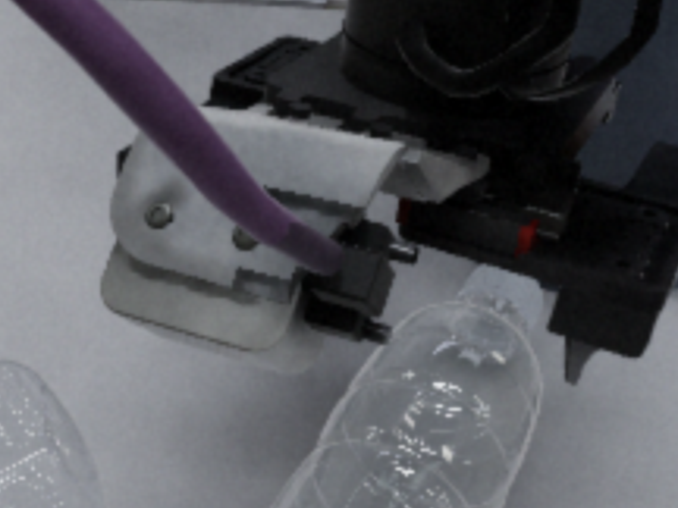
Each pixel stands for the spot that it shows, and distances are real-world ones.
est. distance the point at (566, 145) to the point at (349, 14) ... 6.2 cm.
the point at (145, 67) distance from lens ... 14.8 cm.
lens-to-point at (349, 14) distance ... 28.6 cm.
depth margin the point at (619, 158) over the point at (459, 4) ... 18.3 cm.
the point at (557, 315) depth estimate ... 26.0 cm.
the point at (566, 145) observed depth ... 27.1 cm.
